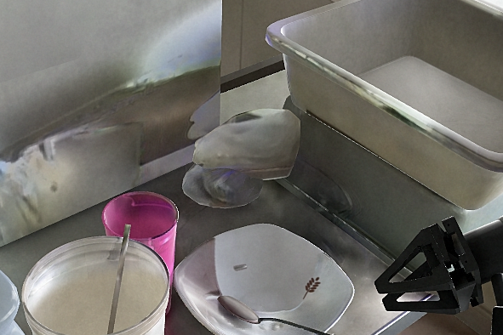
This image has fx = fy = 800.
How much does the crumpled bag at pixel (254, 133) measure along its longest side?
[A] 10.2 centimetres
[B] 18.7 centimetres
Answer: B
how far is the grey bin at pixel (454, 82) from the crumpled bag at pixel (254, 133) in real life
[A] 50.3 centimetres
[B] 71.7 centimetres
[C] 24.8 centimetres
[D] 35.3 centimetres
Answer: D
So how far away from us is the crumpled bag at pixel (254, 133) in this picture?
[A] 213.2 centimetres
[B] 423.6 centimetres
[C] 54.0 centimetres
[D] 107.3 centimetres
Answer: D
